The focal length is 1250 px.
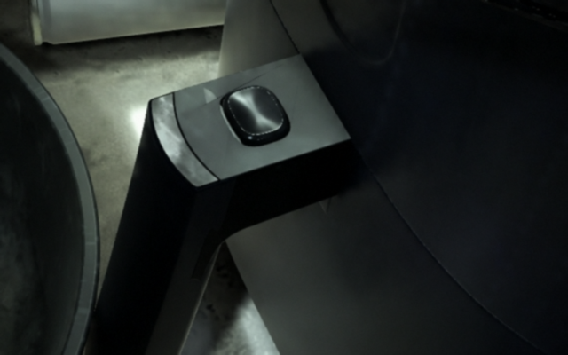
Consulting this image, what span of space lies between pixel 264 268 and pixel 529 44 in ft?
0.698

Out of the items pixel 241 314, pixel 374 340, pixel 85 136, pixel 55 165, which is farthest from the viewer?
pixel 85 136

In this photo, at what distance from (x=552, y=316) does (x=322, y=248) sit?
0.338ft

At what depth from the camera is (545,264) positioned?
28.8cm

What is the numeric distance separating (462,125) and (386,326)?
9.6 centimetres

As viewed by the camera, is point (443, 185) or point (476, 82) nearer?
point (476, 82)

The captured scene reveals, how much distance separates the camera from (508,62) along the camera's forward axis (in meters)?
0.261

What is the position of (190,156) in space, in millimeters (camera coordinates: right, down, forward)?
(-25, -6, 333)

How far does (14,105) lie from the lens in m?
0.475

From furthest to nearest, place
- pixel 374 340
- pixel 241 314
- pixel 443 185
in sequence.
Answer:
pixel 241 314 → pixel 374 340 → pixel 443 185

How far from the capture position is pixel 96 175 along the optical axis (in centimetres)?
52.0

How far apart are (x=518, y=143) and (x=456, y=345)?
82mm

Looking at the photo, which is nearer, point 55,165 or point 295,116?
point 295,116

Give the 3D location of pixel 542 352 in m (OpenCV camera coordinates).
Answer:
(0.064, 0.043, 0.310)

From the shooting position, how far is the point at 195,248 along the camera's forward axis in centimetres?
35.0

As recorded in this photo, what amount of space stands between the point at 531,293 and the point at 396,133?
0.052 metres

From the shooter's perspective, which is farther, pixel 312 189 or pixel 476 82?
pixel 312 189

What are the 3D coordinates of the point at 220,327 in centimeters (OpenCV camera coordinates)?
(-2.4, 5.8, 48.4)

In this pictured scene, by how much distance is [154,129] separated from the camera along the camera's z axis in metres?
0.337

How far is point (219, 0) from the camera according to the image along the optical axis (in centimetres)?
54.0

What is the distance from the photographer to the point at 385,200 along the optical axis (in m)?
0.333

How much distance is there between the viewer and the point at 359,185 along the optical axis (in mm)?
346
